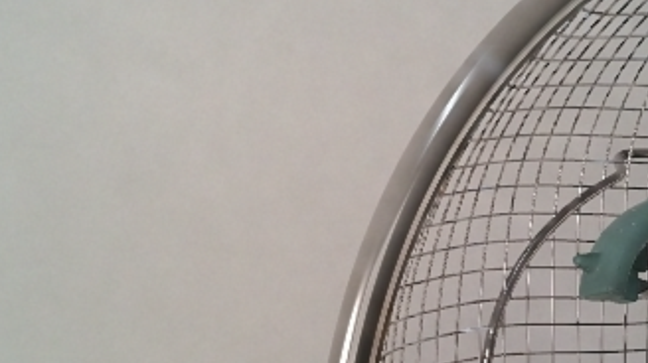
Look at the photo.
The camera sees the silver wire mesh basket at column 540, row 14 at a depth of 100 millimeters.
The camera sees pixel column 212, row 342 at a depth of 223 millimeters.
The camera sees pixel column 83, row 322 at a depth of 215 millimeters.
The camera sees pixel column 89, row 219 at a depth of 217 millimeters.
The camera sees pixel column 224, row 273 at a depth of 224 millimeters.
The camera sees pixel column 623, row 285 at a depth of 146 millimeters.
